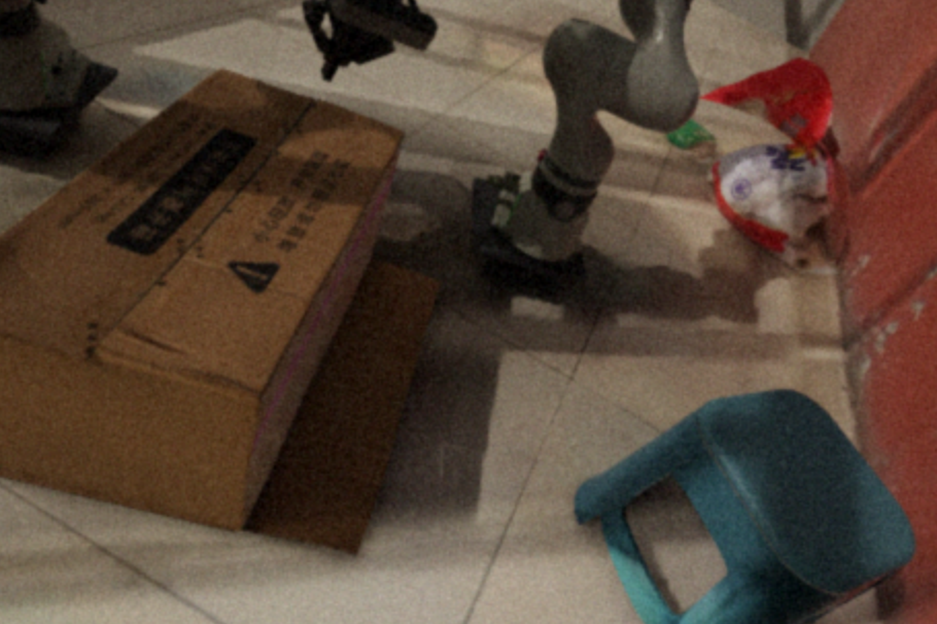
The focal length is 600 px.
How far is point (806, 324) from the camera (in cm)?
151.3
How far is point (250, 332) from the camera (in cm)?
56.7
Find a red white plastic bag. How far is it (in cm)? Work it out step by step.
Location: (800, 225)
Opposite edges: (757, 73), (793, 267)
Span in the image = √((793 - 757)² + (267 - 73)²) = 197 px
True span ≈ 57.9 cm
Distance from the camera = focal length × true span / span in the image = 600 × 57.9 / 197 = 176.3 cm
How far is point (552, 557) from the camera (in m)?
0.83
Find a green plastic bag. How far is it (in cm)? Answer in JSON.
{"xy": [703, 139], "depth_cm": 199.2}
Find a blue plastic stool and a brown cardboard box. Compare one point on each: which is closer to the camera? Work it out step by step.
Blue plastic stool: pixel (808, 478), depth ≈ 71.7 cm
Brown cardboard box: pixel (171, 334), depth ≈ 53.7 cm
Depths: 53.7 < 71.7
Closer to the camera: brown cardboard box
